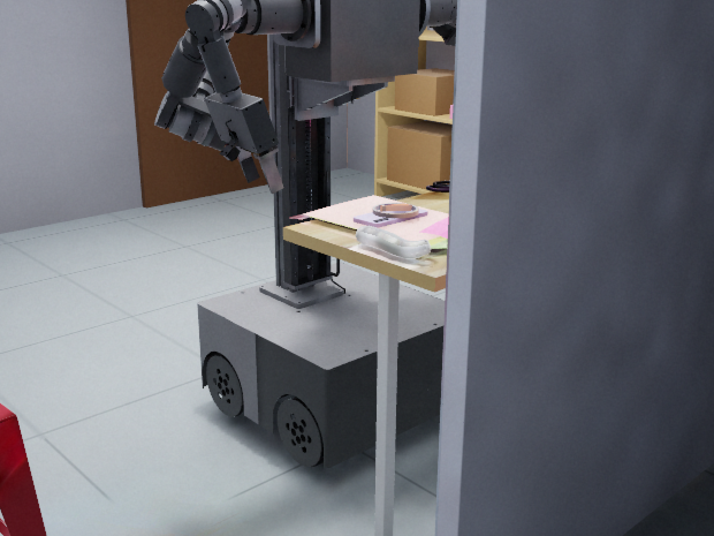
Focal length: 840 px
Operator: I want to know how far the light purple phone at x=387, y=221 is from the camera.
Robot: 5.2 ft
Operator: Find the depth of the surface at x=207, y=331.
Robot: 7.7 ft
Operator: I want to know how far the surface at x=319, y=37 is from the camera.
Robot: 6.1 ft
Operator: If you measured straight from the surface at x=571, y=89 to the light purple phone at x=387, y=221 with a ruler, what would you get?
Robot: 1.4 ft
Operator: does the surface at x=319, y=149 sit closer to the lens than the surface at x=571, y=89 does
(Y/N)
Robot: N
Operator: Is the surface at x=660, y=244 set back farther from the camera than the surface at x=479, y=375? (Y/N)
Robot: Y
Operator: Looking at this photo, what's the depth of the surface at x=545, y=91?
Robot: 4.2 ft
